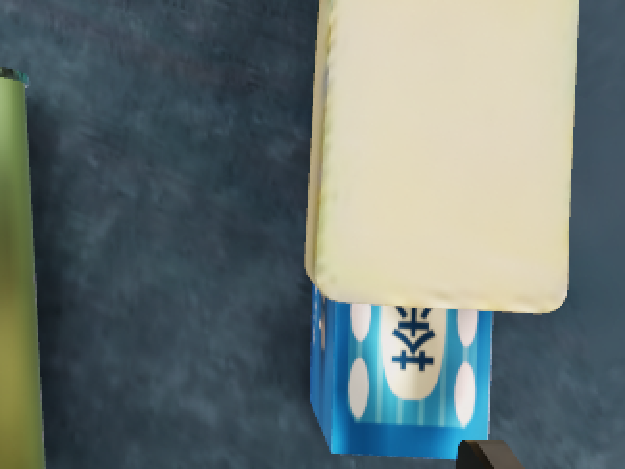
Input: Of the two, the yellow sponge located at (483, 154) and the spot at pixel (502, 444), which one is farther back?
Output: the yellow sponge located at (483, 154)
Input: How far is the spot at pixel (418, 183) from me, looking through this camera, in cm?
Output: 18.5 cm
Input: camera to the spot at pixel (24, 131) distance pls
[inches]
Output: 8.0 in
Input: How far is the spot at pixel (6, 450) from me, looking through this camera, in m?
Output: 0.196 m
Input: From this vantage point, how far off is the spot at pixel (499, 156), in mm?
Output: 188 mm
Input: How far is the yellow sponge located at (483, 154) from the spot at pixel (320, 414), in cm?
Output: 11.2 cm
